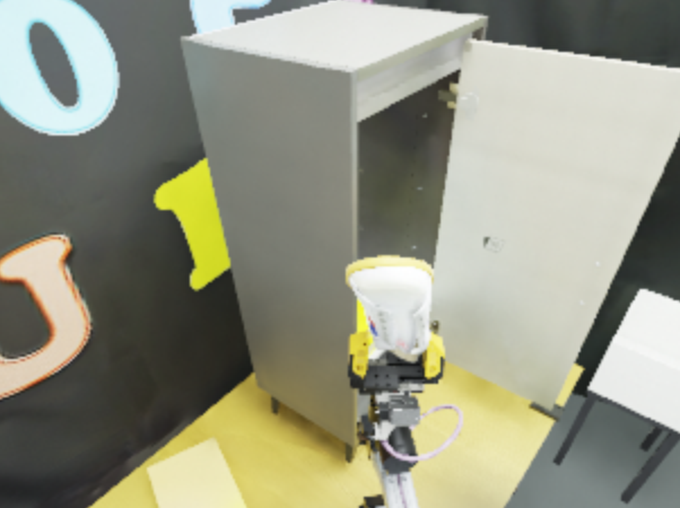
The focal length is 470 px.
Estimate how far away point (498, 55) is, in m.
0.792
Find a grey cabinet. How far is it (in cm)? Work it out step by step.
Position in the image: (559, 213)
Edges: (228, 256), (668, 158)
Size in pixels = sqrt((668 - 228)^2 + (256 - 158)^2) = 451 px
True size: about 78.2 cm
Distance = focal length * true size / size in pixels = 470 * 78.2 / 451 = 81.5 cm
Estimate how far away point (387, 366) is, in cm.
71.6
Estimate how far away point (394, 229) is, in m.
1.178
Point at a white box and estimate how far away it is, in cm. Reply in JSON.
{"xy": [663, 342], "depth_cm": 178.6}
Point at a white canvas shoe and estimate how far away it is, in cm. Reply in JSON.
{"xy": [382, 301], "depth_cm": 52.5}
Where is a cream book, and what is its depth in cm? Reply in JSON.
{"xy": [199, 504], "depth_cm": 110.3}
